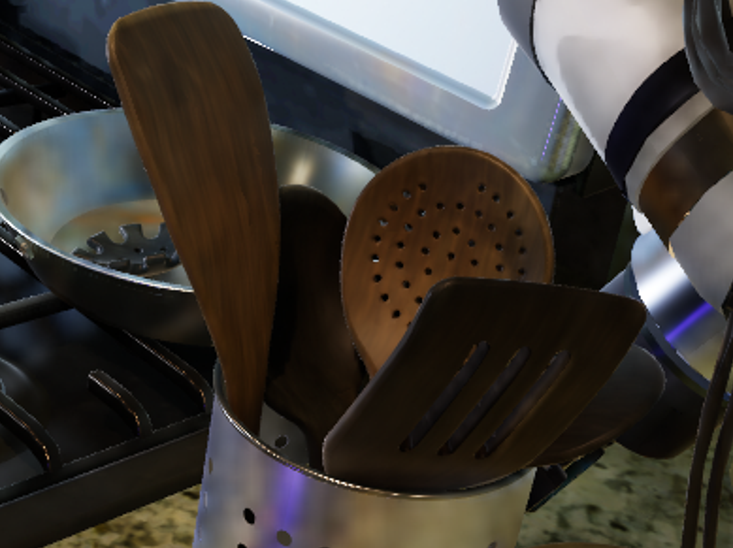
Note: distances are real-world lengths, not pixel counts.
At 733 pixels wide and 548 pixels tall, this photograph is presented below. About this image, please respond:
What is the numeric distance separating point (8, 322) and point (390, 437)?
1.461 ft

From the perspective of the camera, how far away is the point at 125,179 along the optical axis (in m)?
0.98

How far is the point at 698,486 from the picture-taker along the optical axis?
1.515 ft

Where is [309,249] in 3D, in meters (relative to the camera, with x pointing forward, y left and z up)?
(0.547, 0.021, 0.009)

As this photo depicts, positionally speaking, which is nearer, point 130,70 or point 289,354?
point 130,70

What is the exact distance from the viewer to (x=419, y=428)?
1.469ft

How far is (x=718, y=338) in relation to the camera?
553mm

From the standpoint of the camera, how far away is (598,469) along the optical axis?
833mm

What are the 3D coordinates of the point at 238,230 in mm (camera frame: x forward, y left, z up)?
(488, 43, 15)

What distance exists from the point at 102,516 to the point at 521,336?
0.36 metres

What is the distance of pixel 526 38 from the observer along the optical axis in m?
0.50

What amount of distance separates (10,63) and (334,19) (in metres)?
0.40

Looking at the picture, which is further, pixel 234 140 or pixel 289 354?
pixel 289 354

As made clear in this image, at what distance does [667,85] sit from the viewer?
0.45 m

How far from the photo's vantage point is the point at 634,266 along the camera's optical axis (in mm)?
581

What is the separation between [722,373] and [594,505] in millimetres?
370

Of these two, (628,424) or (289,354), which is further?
(289,354)
